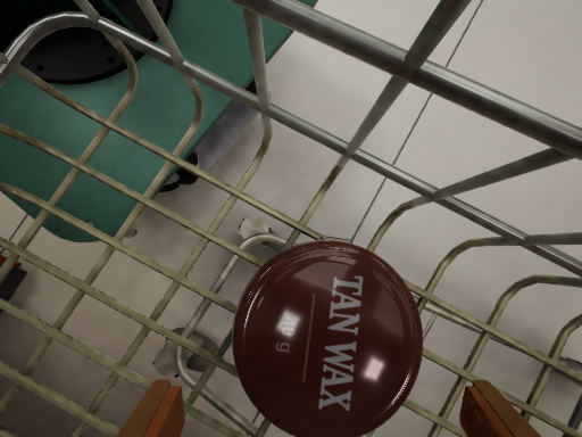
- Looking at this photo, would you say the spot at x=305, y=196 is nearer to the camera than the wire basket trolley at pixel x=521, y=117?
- Nope
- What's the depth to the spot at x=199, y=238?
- 599 mm
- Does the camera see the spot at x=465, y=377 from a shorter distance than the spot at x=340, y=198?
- Yep
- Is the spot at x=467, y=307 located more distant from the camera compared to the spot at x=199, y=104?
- Yep
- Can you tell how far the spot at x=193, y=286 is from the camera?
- 118 mm
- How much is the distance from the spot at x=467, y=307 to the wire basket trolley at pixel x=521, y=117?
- 647 mm
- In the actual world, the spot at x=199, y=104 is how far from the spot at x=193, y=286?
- 72 mm
